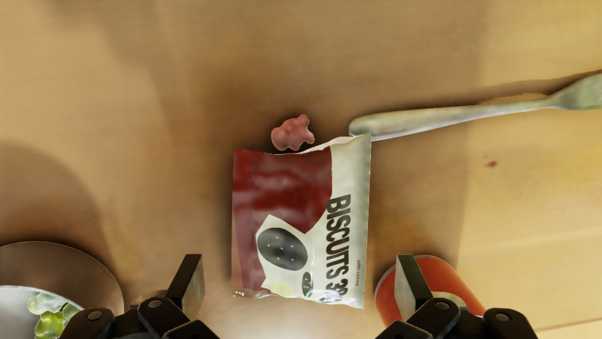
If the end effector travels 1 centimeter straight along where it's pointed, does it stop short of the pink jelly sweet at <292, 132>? Yes
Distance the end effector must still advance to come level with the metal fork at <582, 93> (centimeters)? 5.5 centimeters
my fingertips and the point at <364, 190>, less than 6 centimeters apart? Yes
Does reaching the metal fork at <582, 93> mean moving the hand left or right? Right
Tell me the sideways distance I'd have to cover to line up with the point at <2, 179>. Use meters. Left 0.141 meters
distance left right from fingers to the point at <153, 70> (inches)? Left 2.6 inches
